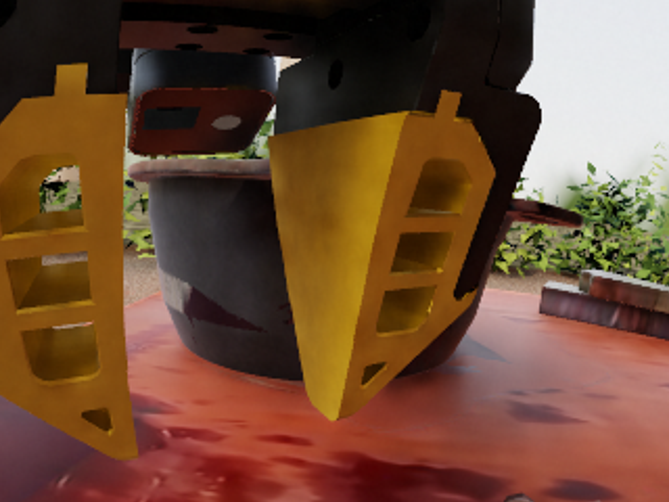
As for the sharpening stone @ 609,291 and pixel 513,51, the farther away is the sharpening stone @ 609,291.
Between the sharpening stone @ 609,291 and the stepped rectangular block @ 567,306, the distance is 4.3 cm.
In this photo, of pixel 101,350 and pixel 233,195, the one closer to the camera is pixel 101,350.
Checking pixel 258,442 against the stepped rectangular block @ 567,306, the one with less depth is pixel 258,442.
As the crow flies, pixel 400,431 to pixel 101,350 is 16.5 cm.
Pixel 333,226 lies at a distance from pixel 513,51 of about 4.2 cm.
The distance separating pixel 258,442 and pixel 233,195 is roughly 10.5 cm.
Pixel 400,431 is at a depth of 21.1 cm.
